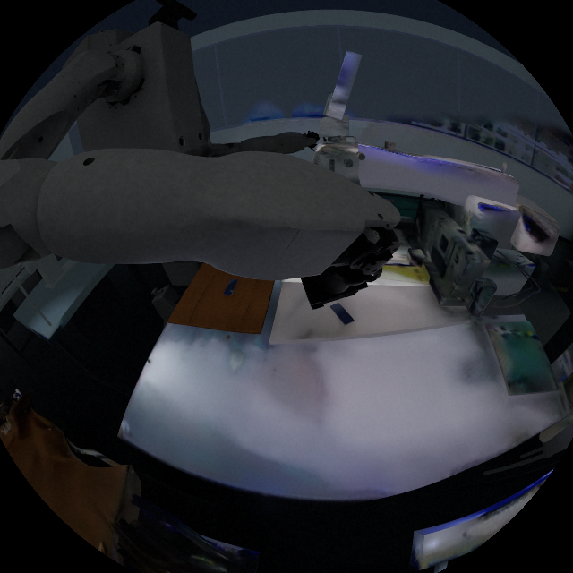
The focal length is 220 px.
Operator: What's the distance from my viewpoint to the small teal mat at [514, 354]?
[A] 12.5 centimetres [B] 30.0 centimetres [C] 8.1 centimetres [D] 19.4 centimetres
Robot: B
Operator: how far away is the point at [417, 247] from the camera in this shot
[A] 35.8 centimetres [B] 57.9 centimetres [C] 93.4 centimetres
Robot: B
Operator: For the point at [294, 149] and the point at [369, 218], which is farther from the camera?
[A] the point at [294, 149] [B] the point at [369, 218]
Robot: A
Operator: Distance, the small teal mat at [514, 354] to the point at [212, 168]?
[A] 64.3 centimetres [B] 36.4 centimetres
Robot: A
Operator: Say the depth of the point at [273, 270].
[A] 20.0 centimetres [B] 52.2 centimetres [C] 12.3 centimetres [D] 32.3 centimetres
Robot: A
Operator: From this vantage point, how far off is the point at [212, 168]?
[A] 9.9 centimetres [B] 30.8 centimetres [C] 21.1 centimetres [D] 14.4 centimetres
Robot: D
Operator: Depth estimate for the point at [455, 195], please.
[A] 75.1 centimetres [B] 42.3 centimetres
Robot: B
